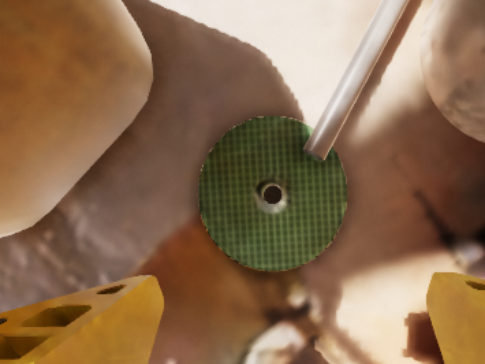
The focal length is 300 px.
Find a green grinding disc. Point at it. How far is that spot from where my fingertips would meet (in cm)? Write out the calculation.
Where the fingertips would meet: at (291, 287), depth ≈ 9.7 cm
Green grinding disc: at (305, 231), depth ≈ 14.7 cm
Forward = object depth − fingertip depth = 14.7 − 9.7 = 5.0 cm
Right of the fingertips ≈ 0.7 cm
Down from the fingertips ≈ -1.6 cm
Straight-line distance = √(forward² + right² + down²) = √(5.0² + 0.7² + (-1.6)²) = 5.3 cm
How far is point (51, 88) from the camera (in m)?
0.087
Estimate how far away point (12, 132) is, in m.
0.088
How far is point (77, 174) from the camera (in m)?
0.136
